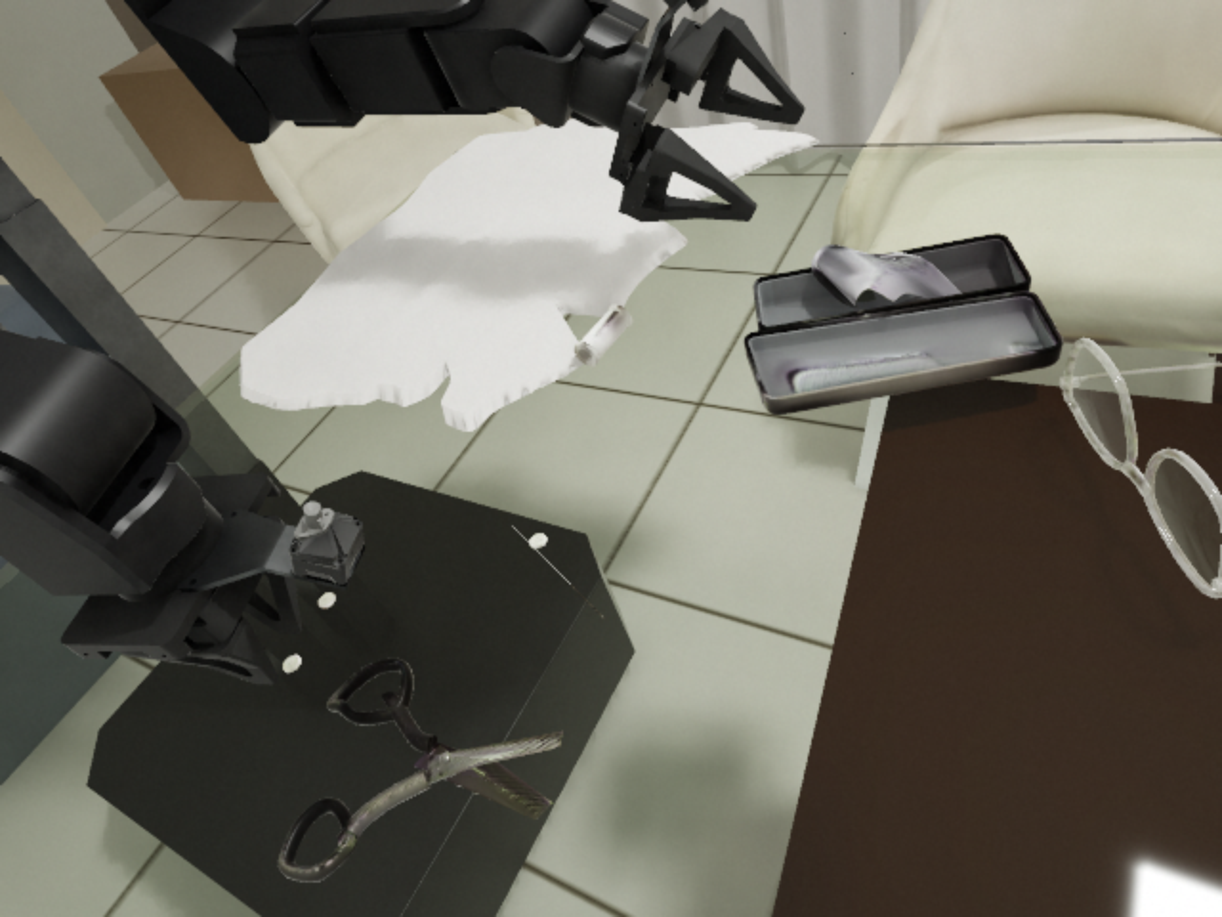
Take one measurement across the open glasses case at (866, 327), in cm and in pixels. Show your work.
Physical span ≈ 18.1 cm
Endpoints: (744, 350), (1038, 297)
Apparent span = √((1038 − 744)² + (350 − 297)²) = 299 px
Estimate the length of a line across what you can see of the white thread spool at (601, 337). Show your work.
Physical span ≈ 5.4 cm
Endpoints: (580, 360), (628, 310)
Apparent span = √((628 − 580)² + (360 − 310)²) = 69 px
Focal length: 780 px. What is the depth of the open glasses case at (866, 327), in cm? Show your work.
Depth = focal length × physical span / apparent span = 780 × 18.1 / 299 = 47.2 cm
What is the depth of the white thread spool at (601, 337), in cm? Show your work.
Depth = focal length × physical span / apparent span = 780 × 5.4 / 69 = 61.0 cm
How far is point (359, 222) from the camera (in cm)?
165.3
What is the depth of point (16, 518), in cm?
30.7
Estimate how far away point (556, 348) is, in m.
0.603
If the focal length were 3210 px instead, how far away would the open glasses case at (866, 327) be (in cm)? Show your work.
Depth = focal length × physical span / apparent span = 3210 × 18.1 / 299 = 194.3 cm
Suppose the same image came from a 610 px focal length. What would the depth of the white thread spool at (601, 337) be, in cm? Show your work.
Depth = focal length × physical span / apparent span = 610 × 5.4 / 69 = 47.7 cm
